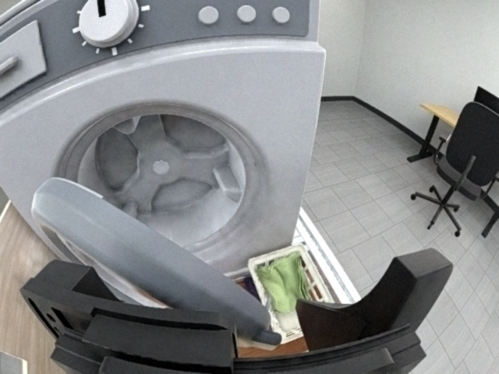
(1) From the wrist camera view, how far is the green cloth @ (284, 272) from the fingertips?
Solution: 225 mm
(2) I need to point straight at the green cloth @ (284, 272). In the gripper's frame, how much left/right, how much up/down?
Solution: right: 69 mm and down: 123 mm
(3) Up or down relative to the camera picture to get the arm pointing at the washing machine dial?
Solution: up
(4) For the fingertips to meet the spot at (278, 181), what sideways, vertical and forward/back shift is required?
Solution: right: 42 mm, up: 54 mm and forward: 132 mm
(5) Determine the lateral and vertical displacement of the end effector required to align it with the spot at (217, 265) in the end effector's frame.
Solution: left: 42 mm and down: 97 mm
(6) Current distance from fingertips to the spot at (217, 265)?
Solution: 198 mm
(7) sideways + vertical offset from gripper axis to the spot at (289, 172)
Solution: right: 54 mm and up: 64 mm
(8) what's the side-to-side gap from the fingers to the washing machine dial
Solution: left: 102 mm
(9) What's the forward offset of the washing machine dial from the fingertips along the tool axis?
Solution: 19 mm
